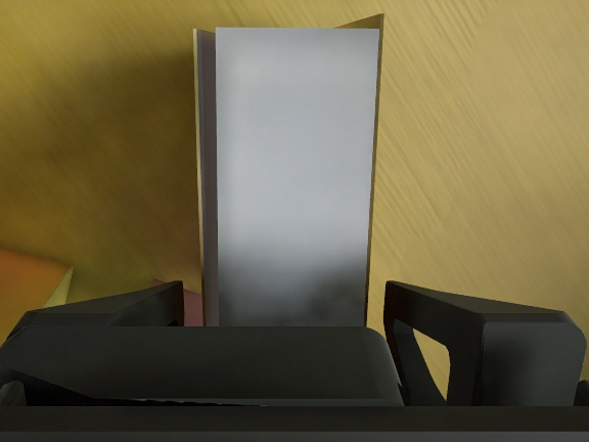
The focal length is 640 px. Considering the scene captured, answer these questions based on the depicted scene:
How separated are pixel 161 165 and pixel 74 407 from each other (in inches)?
13.26

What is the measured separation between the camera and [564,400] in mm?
127

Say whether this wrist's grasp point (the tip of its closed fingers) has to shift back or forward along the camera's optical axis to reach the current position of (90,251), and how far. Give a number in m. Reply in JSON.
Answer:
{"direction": "forward", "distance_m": 0.236}

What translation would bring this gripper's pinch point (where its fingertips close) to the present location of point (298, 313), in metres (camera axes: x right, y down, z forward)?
(0.004, -0.001, -0.033)

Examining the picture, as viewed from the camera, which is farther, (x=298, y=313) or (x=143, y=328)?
(x=298, y=313)

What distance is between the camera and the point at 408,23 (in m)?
0.406

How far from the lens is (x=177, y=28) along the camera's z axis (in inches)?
15.70

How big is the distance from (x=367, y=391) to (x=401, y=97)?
0.341 meters

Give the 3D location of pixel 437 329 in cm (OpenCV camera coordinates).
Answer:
(3.2, 2.5, 14.6)

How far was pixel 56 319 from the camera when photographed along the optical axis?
117 mm

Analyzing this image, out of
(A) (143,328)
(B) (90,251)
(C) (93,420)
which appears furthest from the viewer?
(B) (90,251)

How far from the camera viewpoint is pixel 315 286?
0.538 ft

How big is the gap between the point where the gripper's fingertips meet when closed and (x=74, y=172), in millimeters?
270

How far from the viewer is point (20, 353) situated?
0.357ft

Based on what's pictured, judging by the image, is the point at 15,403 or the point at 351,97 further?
the point at 351,97

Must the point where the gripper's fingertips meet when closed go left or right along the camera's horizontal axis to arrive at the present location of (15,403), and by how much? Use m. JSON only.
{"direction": "left", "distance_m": 0.041}

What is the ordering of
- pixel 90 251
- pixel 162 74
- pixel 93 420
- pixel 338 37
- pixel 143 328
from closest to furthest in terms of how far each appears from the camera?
pixel 93 420, pixel 143 328, pixel 338 37, pixel 162 74, pixel 90 251

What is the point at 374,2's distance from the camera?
0.401 m

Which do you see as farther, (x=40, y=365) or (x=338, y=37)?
(x=338, y=37)

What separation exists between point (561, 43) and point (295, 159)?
1.067ft

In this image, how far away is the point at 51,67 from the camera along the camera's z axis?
40.1 centimetres

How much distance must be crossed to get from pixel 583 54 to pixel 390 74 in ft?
0.406

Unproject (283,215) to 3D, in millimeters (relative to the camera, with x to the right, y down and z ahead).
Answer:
(-3, -1, 159)

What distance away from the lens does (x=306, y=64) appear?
0.149 metres

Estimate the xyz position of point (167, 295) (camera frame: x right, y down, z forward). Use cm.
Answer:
(-3.4, 2.0, 16.6)

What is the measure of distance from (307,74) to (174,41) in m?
0.275

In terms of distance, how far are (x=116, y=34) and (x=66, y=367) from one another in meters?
0.331
